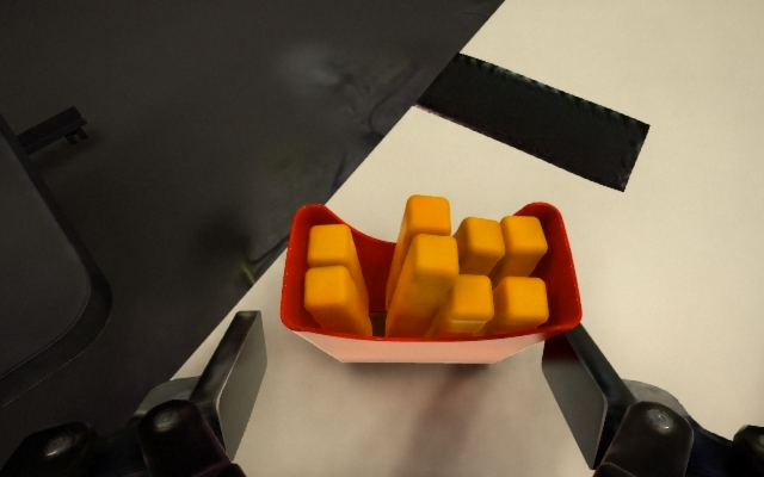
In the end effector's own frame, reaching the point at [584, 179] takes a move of 92 mm to the right, 21 mm up and 81 mm forward.
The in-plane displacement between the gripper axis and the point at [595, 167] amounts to 98 mm to the right and 26 mm up.
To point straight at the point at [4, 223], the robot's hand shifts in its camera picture up.
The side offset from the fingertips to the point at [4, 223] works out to 143 mm to the left.
